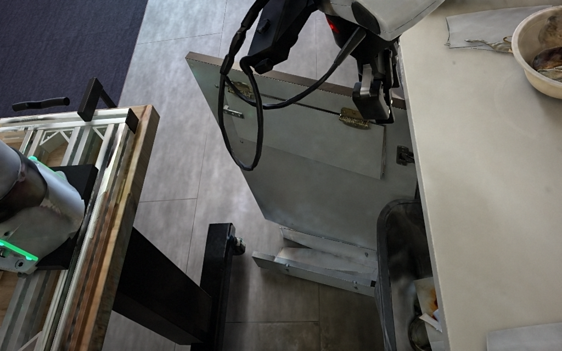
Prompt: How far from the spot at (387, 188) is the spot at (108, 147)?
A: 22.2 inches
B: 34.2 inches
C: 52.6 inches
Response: A: 22.2 inches

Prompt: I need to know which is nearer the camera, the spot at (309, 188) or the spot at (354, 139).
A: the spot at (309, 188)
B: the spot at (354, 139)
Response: B: the spot at (354, 139)

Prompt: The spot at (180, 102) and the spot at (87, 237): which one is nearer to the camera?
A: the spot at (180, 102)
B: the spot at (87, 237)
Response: B: the spot at (87, 237)

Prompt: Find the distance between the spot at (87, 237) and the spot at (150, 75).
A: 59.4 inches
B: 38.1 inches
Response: A: 59.4 inches

